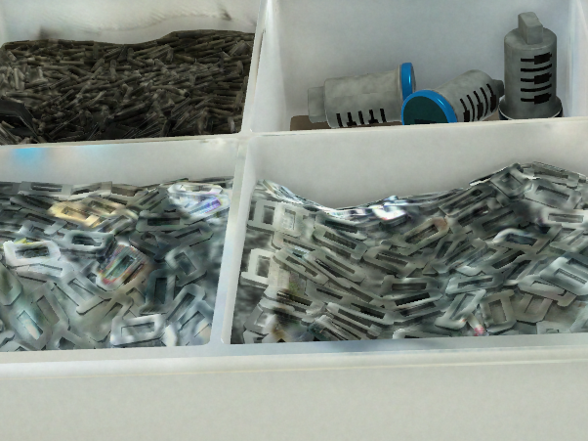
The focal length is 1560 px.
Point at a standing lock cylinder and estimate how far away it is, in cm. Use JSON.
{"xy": [520, 59], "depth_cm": 40.0}
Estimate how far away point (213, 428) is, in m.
0.293
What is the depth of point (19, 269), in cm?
33.1
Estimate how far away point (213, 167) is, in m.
0.348
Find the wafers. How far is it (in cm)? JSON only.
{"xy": [15, 287], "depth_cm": 32.8}
